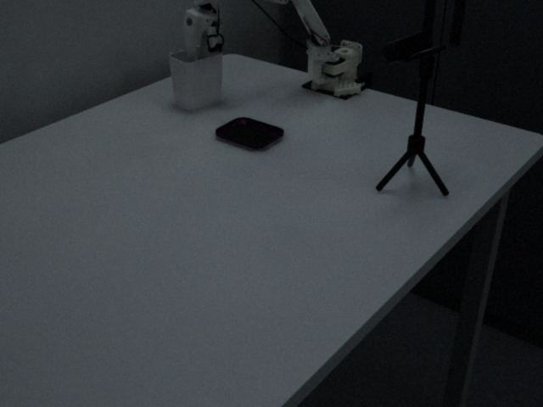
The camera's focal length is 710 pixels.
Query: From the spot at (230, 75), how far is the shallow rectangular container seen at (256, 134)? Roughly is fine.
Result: 0.3 m
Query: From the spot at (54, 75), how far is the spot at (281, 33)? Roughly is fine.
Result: 0.7 m
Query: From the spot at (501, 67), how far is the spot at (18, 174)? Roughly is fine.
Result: 1.0 m
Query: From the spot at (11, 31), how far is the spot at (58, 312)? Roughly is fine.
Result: 0.6 m
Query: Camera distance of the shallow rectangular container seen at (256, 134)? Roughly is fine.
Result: 1.3 m
